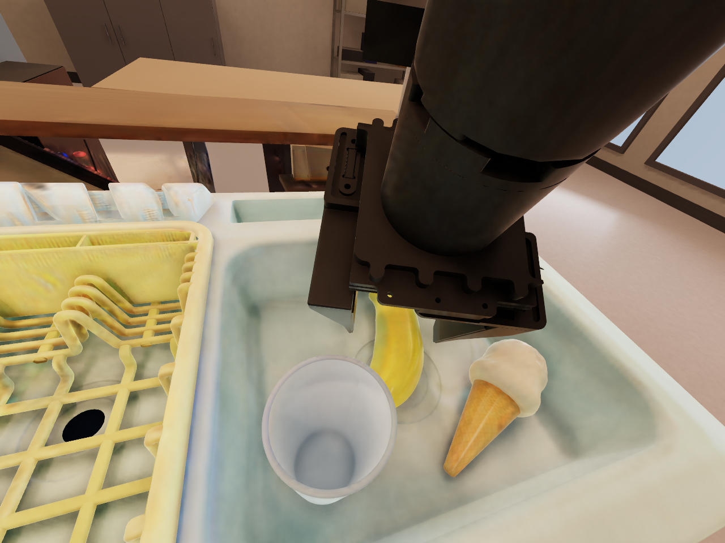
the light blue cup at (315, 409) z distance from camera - 14.5 cm.
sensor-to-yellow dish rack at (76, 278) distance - 16.2 cm.
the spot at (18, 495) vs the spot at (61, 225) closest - The spot at (18, 495).
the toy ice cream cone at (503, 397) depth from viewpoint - 16.0 cm.
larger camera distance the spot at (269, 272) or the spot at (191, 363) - The spot at (269, 272).
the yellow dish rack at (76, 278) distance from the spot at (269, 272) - 10.6 cm.
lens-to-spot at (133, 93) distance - 40.1 cm.
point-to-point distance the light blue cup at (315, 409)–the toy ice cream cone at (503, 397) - 10.5 cm.
